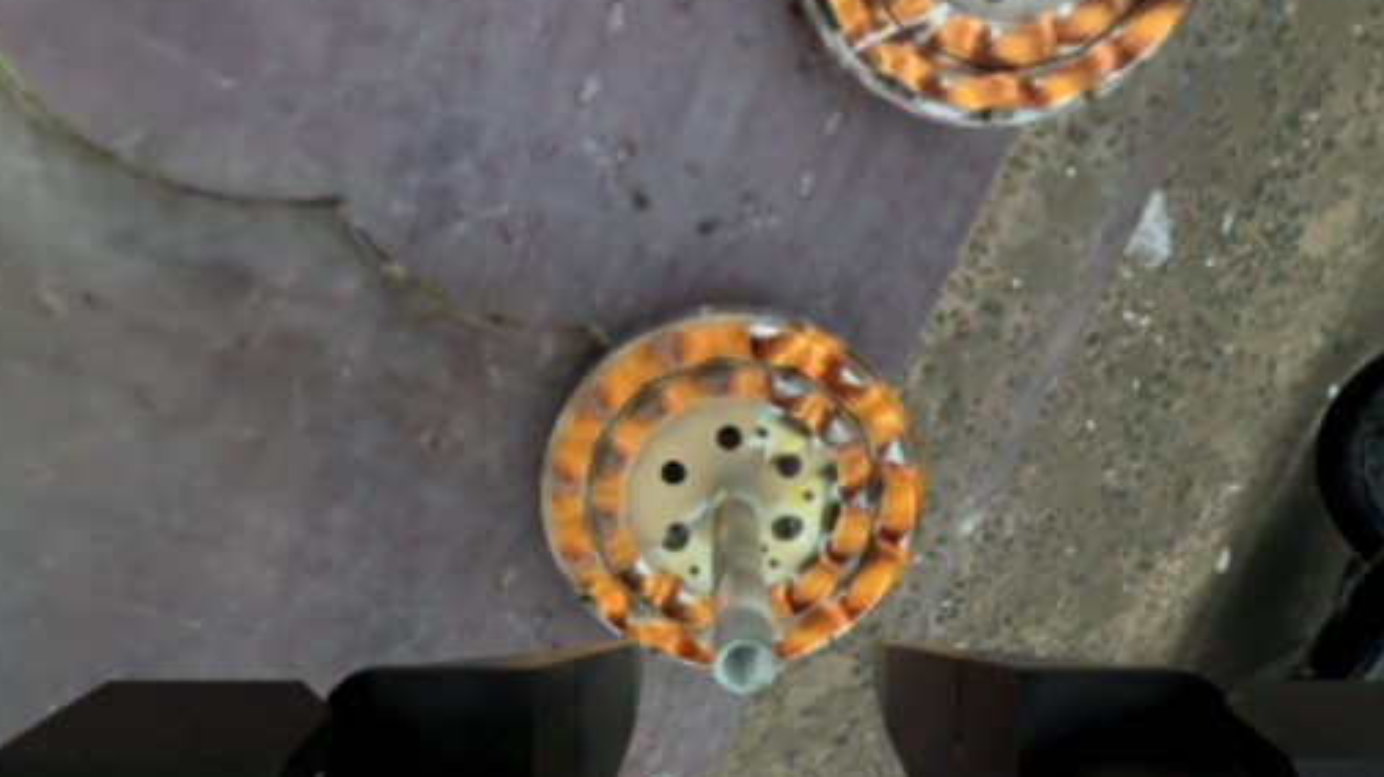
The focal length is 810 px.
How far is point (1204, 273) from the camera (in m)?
1.570
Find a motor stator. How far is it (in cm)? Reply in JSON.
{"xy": [737, 361], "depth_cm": 25.4}
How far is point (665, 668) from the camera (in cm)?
32.2
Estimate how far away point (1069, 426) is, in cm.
158.6
